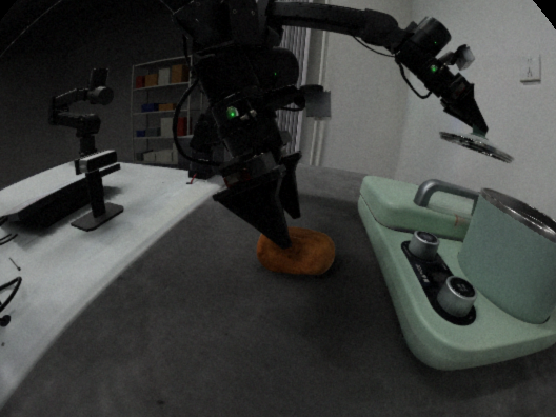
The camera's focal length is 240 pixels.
**Question:** Figure out the depth difference between the clear lid located at (480,146) and the closer light green cooking appliance located at (443,321)
**Answer:** 5.0 in.

**Question:** What is the depth value of the point at (463,156)?
**Answer:** 26.9 in.

**Question:** Find the real distance, not the image one, between the light green cooking appliance located at (443,321) and the green small pot located at (519,241).
**Answer:** 4.0 in.

**Question:** Report the depth value at the green small pot located at (519,241).
**Answer:** 4.9 in.

**Question:** quick check: the point at (477,72) or the point at (452,328) closer to cam?
**Answer:** The point at (452,328).

**Question:** How far is the point at (197,138) from me, looking through this camera?
**Answer:** 21.1 in.

**Question:** How far back from the lens is the point at (180,240)?
**Answer:** 12.4 in.

**Question:** At what distance from the camera does the point at (216,113) appear?
**Answer:** 8.4 in.

